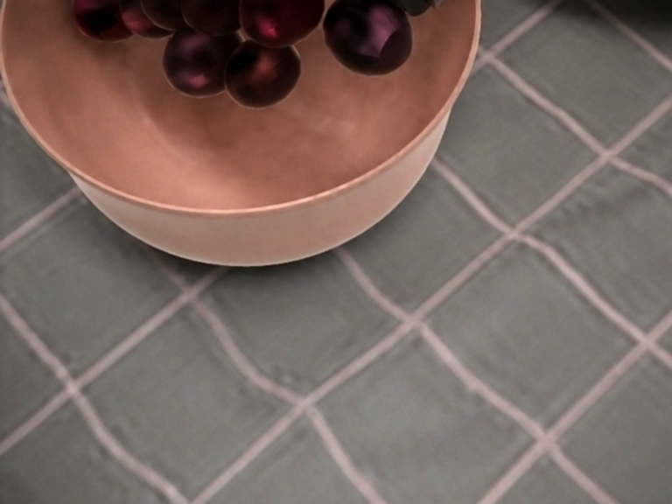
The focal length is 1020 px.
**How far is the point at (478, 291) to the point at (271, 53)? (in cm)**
8.4 cm

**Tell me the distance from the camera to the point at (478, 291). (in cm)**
26.9 cm

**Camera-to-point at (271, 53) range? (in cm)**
23.6 cm

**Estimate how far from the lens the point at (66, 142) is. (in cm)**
25.7 cm

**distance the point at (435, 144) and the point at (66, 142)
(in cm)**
9.3 cm

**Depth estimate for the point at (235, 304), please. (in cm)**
27.2 cm

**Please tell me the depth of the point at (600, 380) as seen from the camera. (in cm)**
25.9 cm

